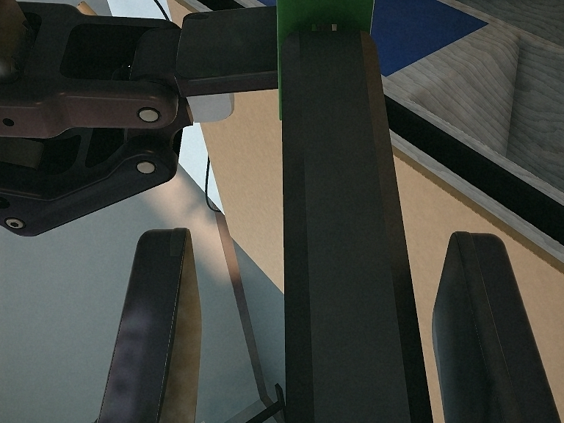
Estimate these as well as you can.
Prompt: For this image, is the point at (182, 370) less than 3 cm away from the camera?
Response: No

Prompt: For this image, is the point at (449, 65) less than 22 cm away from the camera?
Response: No

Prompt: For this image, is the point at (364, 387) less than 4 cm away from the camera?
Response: No

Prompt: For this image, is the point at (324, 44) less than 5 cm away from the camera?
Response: No

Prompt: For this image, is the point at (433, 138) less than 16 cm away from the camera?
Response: No

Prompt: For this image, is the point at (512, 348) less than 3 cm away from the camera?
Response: No

